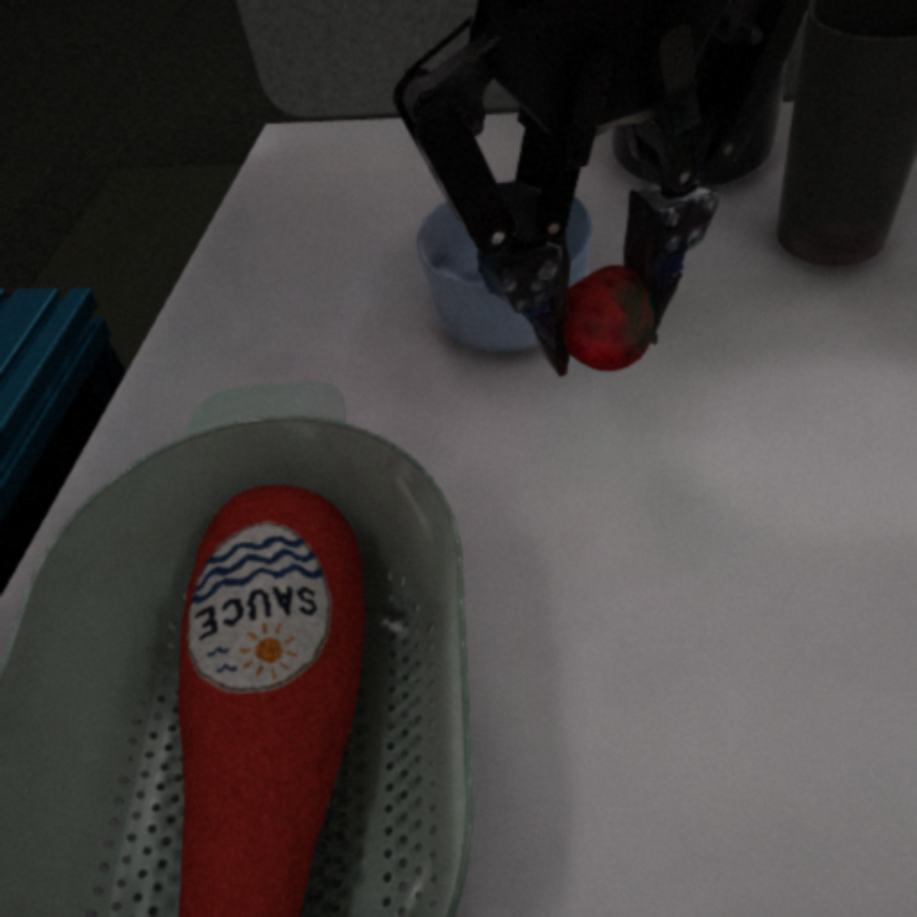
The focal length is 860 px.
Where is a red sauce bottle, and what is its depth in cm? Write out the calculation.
Position in the image: (276, 779)
Edges: (177, 697), (354, 709)
Size in the image = √((354 - 177)² + (709 - 697)²) = 177 px
True size ≈ 7.1 cm
Depth = focal length · true size / size in the image = 860 · 7.1 / 177 = 34.5 cm
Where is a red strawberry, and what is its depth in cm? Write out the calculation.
Position in the image: (595, 326)
Edges: (608, 265), (608, 370)
Size in the image = 370 - 265 = 105 px
True size ≈ 4.3 cm
Depth = focal length · true size / size in the image = 860 · 4.3 / 105 = 35.2 cm
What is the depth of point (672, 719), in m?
0.380
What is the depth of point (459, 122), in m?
0.255
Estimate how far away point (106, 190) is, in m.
1.901
